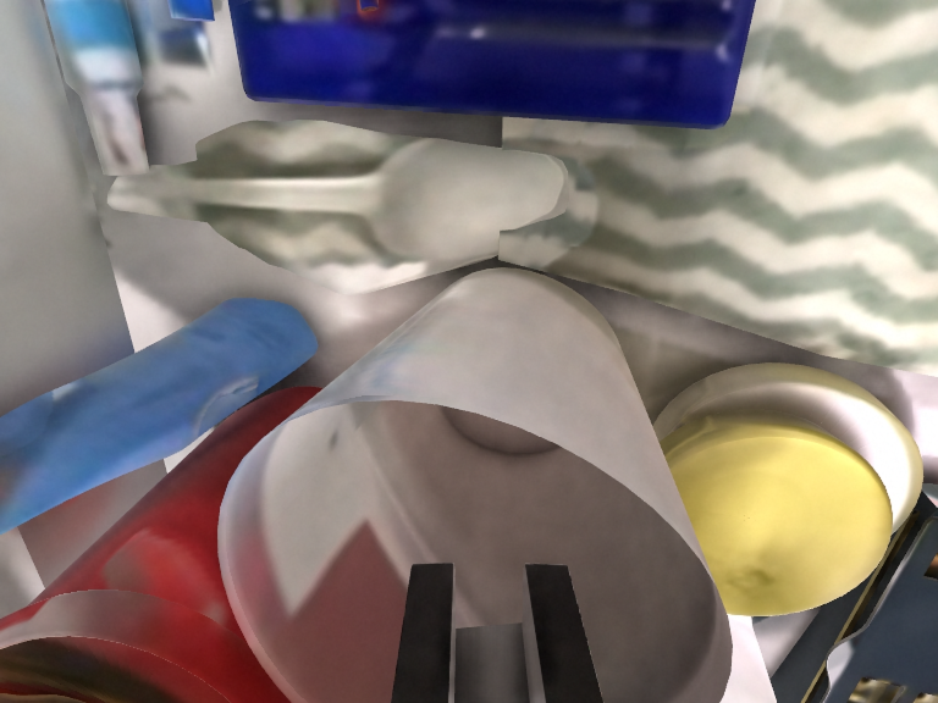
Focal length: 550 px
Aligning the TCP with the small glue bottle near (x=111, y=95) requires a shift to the left.
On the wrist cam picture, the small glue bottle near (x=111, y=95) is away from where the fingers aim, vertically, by nine centimetres up.
